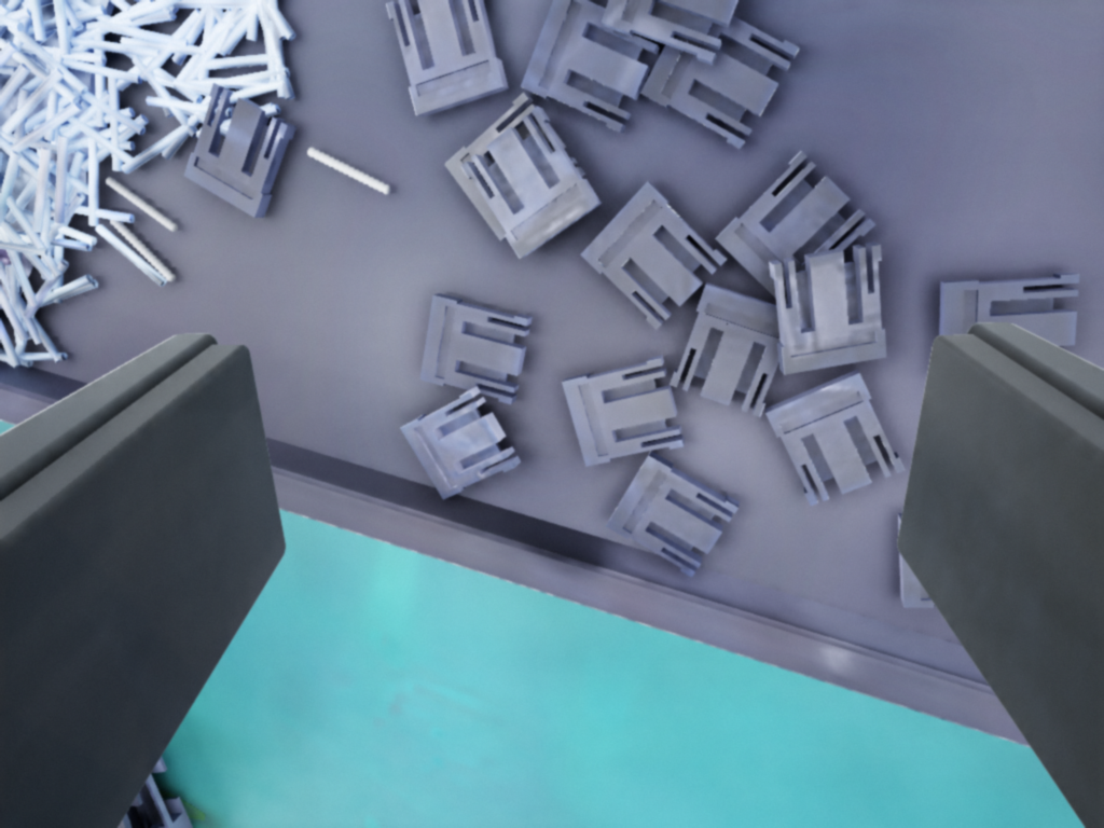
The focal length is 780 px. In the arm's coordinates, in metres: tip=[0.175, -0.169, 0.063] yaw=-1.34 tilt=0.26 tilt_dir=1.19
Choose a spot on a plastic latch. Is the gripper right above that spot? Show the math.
Plastic latch: pixel (538, 211)
Where the gripper would land: (674, 320)
Offset right in the image ~ -0.025 m
Offset up in the image ~ 0.021 m
Image right, in the arm's axes = (cos(yaw), sin(yaw)) = (cos(-1.34), sin(-1.34)) = (0.229, -0.973)
Image up, in the arm's axes = (-sin(yaw), cos(yaw)) = (0.973, 0.229)
Move = offset right * image right + offset up * image up = -0.025 * (0.229, -0.973) + 0.021 * (0.973, 0.229) = (0.015, 0.029) m
Target = tip + move = (0.175, -0.169) + (0.015, 0.029) = (0.190, -0.140) m
Distance to move = sqrt(0.015**2 + 0.029**2) = 0.033 m
Lined up (within 0.02 m)? 0.033 >= 0.02, so no
